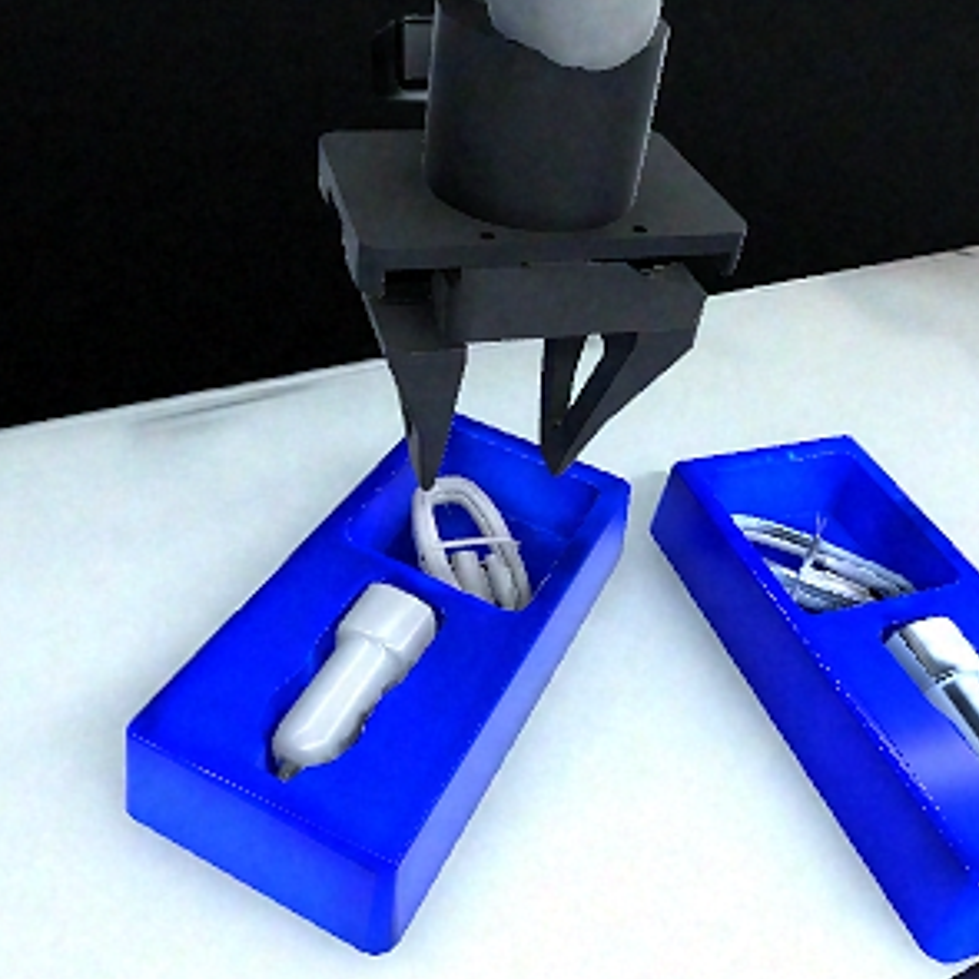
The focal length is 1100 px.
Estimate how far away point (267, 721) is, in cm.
28.2
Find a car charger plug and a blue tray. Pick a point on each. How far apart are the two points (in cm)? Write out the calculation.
Car charger plug: pixel (934, 658), depth ≈ 31.5 cm
Blue tray: pixel (207, 764), depth ≈ 26.4 cm
Offset in the image plane ≈ 19.5 cm
Depth offset = 31.5 − 26.4 = 5.1 cm
Total distance = √(offset in the image plane² + depth offset²) = √(19.5² + 5.1²) = 20.2 cm
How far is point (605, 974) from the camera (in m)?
0.265
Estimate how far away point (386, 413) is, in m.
0.436
